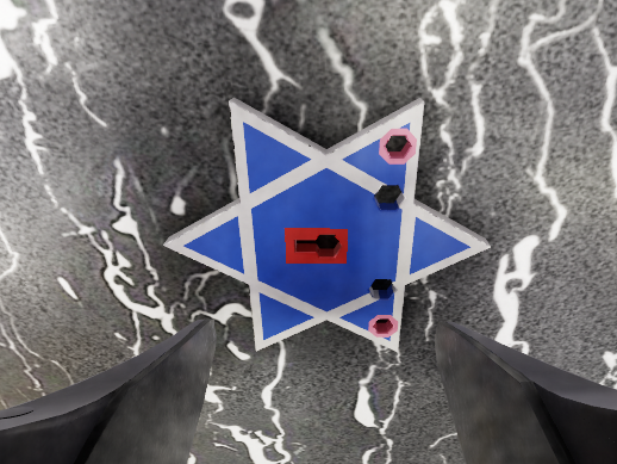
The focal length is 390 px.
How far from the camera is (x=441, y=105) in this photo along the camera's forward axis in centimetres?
11.4

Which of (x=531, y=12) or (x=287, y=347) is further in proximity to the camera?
(x=287, y=347)

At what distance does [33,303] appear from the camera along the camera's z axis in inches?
6.32

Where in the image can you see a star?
(275,199)

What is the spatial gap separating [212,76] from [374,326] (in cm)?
10.4

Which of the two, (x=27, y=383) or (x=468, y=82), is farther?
(x=27, y=383)

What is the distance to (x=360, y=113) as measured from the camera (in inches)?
4.60

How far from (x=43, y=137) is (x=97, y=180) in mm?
20

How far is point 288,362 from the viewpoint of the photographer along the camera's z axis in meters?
0.170

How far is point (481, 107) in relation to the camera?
0.373 feet

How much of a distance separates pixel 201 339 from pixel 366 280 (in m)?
0.058

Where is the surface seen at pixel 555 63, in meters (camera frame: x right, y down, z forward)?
(0.072, -0.049, 0.106)

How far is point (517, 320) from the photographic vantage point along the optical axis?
0.501 ft

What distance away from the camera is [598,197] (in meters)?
0.126

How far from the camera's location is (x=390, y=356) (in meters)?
0.165

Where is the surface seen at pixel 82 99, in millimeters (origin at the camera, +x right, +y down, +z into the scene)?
(-68, -40, 120)

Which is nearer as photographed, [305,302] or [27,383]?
[305,302]

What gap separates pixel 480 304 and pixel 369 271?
49mm
